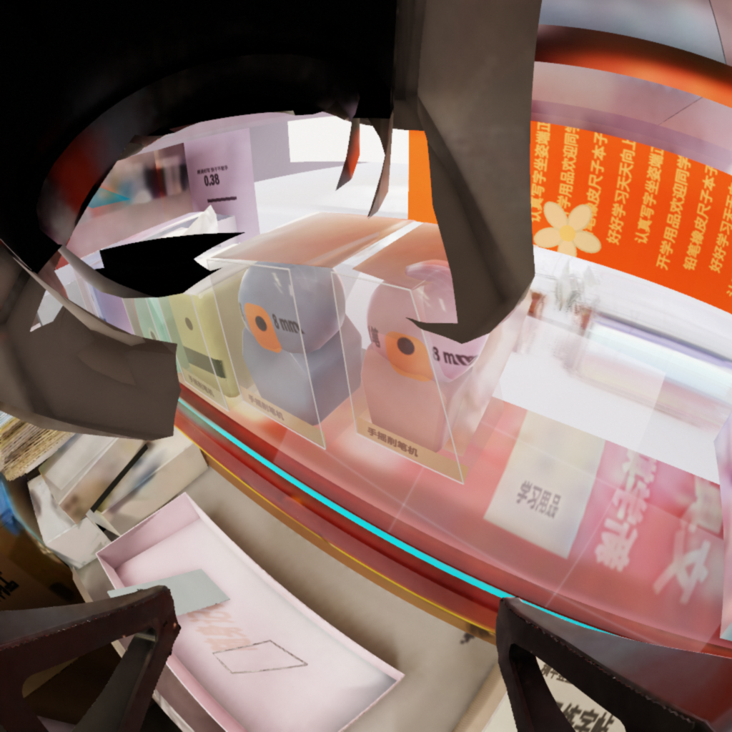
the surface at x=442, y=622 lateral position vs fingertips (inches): 3.9 to the right
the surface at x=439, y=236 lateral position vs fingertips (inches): 2.3 to the right
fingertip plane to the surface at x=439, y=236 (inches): 6.1
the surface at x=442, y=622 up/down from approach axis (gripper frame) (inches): 9.7 down
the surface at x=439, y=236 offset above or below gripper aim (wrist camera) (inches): 5.8 up
